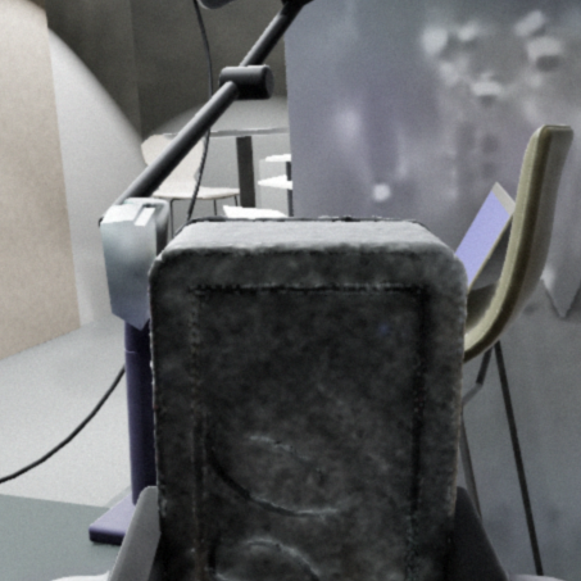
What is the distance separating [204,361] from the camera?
0.404 feet

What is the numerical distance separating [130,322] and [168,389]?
374mm

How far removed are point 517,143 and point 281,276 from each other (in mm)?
1250

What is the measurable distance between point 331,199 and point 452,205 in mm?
224

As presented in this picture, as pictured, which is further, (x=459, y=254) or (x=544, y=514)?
(x=544, y=514)

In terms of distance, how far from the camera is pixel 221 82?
2.095 feet

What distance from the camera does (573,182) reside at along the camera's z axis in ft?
4.143

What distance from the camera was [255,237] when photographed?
0.124 m

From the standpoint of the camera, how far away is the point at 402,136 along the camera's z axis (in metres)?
1.351

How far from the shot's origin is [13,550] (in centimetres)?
49.1

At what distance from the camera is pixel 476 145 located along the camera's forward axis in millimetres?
1308

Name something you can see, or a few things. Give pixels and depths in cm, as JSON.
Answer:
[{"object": "dark grey block", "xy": [285, 503], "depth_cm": 12.7}, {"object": "seat", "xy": [545, 155], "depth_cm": 85.5}]

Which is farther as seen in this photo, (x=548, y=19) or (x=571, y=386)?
(x=571, y=386)

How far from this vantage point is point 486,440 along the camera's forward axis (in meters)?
1.405

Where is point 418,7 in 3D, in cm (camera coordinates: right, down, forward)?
(21.8, -48.2, 129.7)

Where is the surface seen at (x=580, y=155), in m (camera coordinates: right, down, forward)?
(0.477, -0.221, 1.251)

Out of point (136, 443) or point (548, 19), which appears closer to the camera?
point (136, 443)

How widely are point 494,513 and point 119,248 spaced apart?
1157 mm
